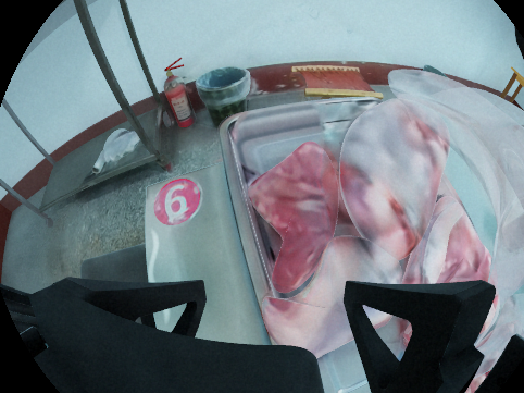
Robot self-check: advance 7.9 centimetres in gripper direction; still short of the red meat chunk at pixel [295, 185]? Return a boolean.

true

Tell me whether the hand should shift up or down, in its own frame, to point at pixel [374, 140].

up

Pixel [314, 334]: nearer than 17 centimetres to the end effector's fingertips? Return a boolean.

true

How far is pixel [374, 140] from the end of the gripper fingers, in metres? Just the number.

0.209

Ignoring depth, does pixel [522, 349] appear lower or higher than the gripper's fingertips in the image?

lower

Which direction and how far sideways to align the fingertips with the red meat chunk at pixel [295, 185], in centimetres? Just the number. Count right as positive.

1.9

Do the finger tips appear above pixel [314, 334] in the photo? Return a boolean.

true

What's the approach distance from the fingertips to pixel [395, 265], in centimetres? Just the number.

6.3

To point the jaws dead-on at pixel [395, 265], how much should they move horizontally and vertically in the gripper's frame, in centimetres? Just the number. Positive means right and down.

[11.5, 1.6]

